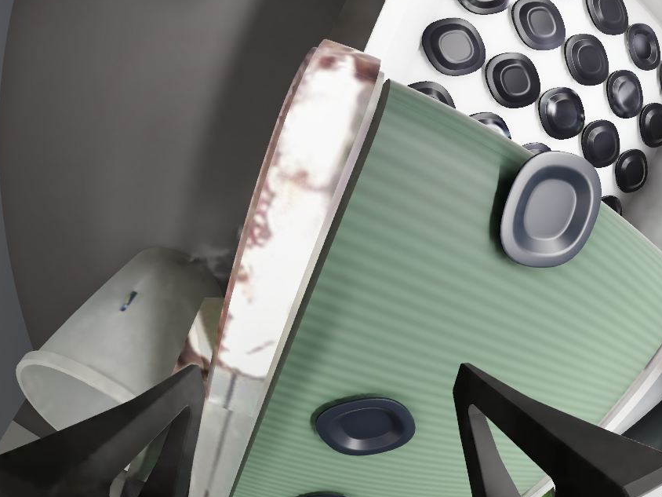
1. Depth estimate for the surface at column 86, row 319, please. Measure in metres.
0.855 metres.
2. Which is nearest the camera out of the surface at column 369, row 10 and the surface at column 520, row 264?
The surface at column 520, row 264.
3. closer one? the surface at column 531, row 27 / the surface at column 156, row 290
The surface at column 531, row 27.
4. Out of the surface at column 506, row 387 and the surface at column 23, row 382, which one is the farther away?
The surface at column 23, row 382.
